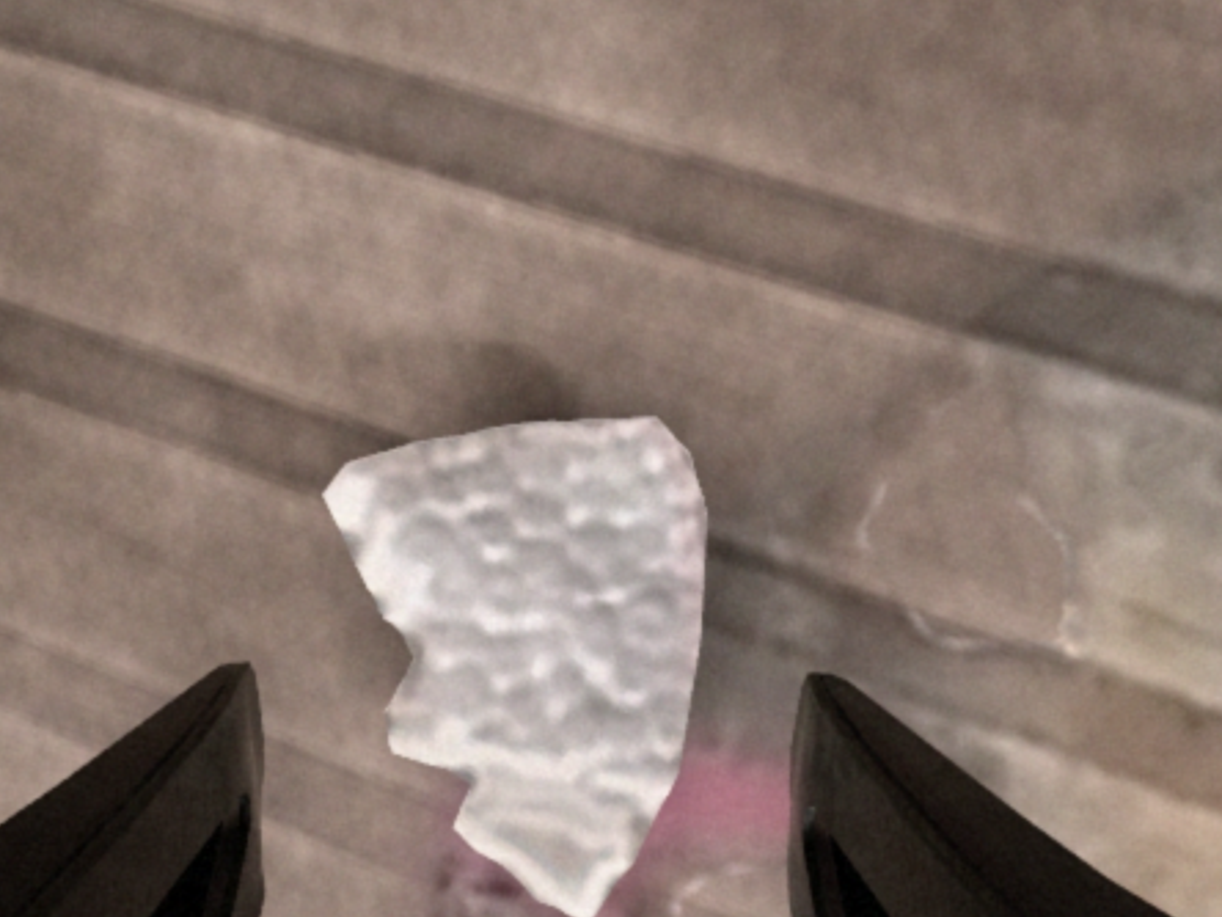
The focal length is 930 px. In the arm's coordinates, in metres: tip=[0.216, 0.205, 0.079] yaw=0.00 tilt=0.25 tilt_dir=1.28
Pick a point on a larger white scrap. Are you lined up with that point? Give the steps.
Larger white scrap: pixel (573, 598)
Spot straight below the gripper: (516, 689)
Offset right in the picture ≈ 0.007 m
Offset up in the picture ≈ 0.010 m
Picture right, in the arm's axes = (cos(yaw), sin(yaw)) = (cos(0.00), sin(0.00)) = (1.000, 0.000)
Picture up, in the arm's axes = (-sin(yaw), cos(yaw)) = (0.000, 1.000)
Move = offset right × picture right + offset up × picture up = 0.007 × (1.000, 0.000) + 0.010 × (0.000, 1.000) = (0.007, 0.010) m
Target = tip + move = (0.216, 0.205) + (0.007, 0.010) = (0.223, 0.215) m
Distance to move = √(0.007² + 0.010²) = 0.012 m
Lined up (within 0.02 m)? 0.012 < 0.02, so yes
